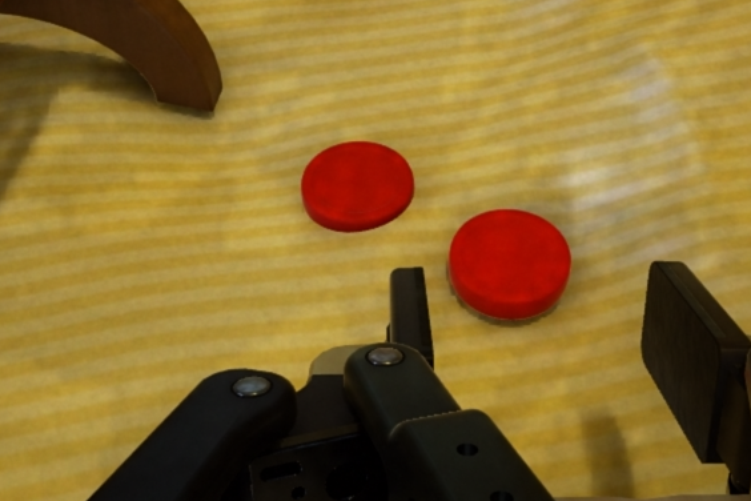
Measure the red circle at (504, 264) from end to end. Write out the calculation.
Actual size ~ 3.1 cm
Edge pixels: (448, 264), (570, 264)
Size in the image = 570 - 448 = 122 px
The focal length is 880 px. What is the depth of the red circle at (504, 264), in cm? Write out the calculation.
Depth = focal length * actual size / size in the image = 880 * 3.1 / 122 = 22.4 cm
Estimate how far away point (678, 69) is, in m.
0.261
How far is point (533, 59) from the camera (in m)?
0.279
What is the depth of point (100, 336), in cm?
22.0
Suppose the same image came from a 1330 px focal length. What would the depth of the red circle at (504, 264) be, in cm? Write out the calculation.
Depth = focal length * actual size / size in the image = 1330 * 3.1 / 122 = 33.8 cm
